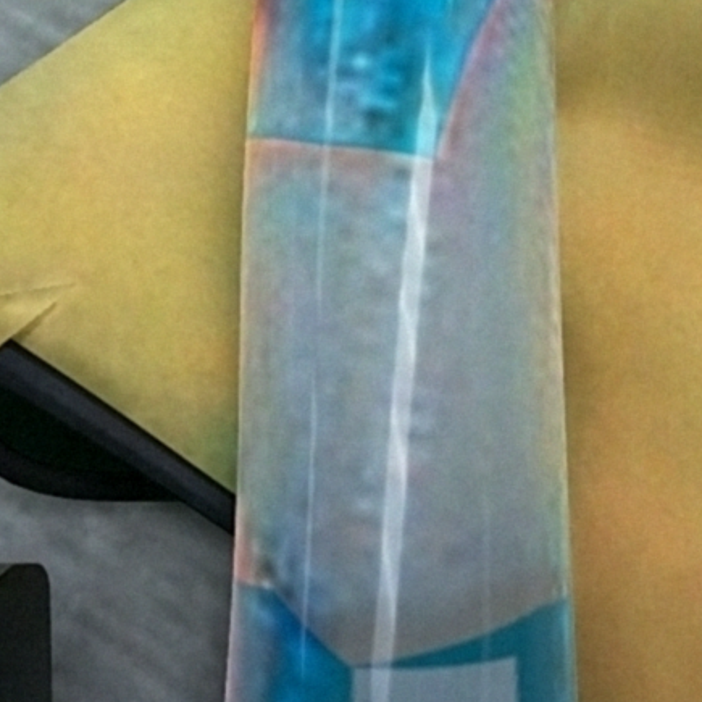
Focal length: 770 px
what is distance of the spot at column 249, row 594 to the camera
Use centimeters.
9.7 cm
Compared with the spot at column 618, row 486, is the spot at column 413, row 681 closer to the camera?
Yes
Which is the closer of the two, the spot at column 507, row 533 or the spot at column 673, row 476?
The spot at column 507, row 533
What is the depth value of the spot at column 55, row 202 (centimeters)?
11.4 cm
